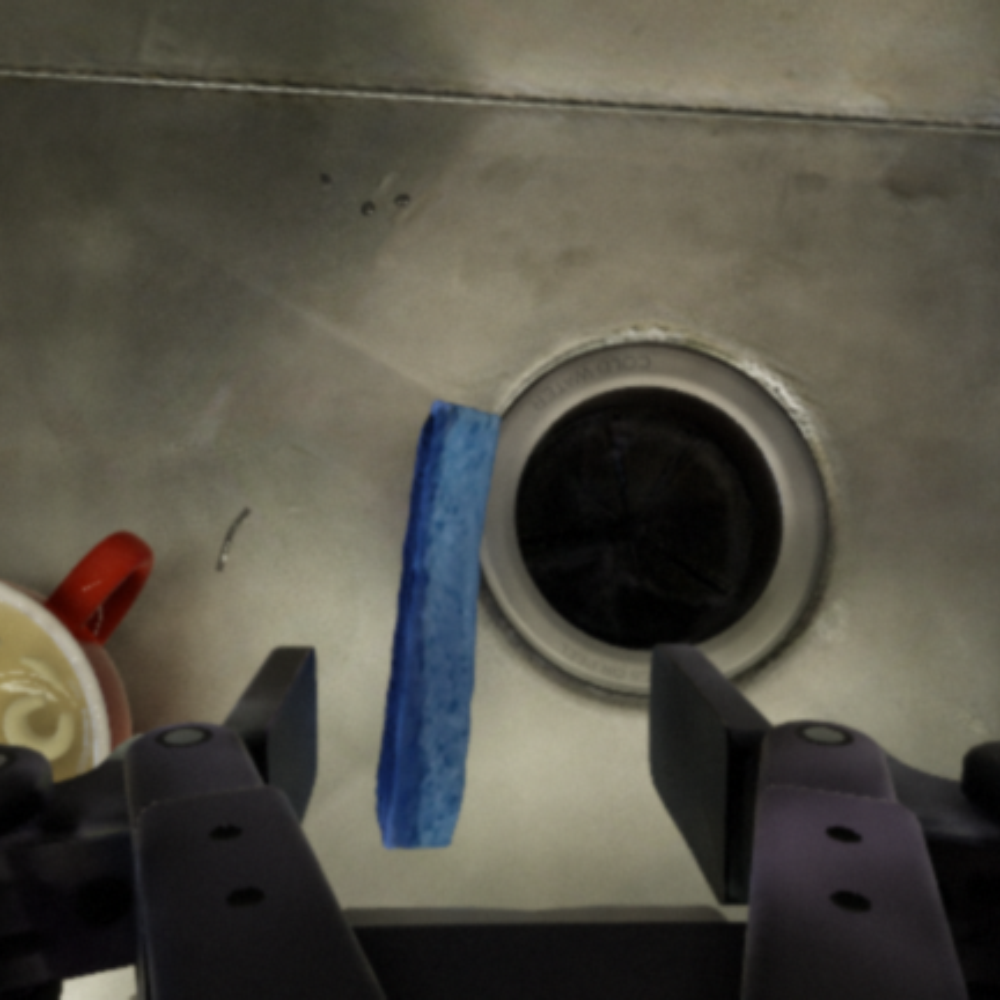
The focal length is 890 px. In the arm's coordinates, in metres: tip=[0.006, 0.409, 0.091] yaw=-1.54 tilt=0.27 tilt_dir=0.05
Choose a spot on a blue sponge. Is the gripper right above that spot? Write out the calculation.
Blue sponge: pixel (440, 656)
Spot straight below the gripper: (470, 677)
Gap right in the image: about -0.008 m
Gap up in the image: about 0.005 m
Image right, in the arm's axes = (cos(yaw), sin(yaw)) = (cos(-1.54), sin(-1.54)) = (0.031, -1.000)
Image up, in the arm's axes = (-sin(yaw), cos(yaw)) = (1.000, 0.031)
Move = gap right * image right + gap up * image up = -0.008 * (0.031, -1.000) + 0.005 * (1.000, 0.031) = (0.005, 0.008) m
Target = tip + move = (0.006, 0.409) + (0.005, 0.008) = (0.011, 0.417) m
Length of the move = sqrt(0.005^2 + 0.008^2) = 0.009 m
Lined up (within 0.02 m)? 0.009 < 0.02, so yes
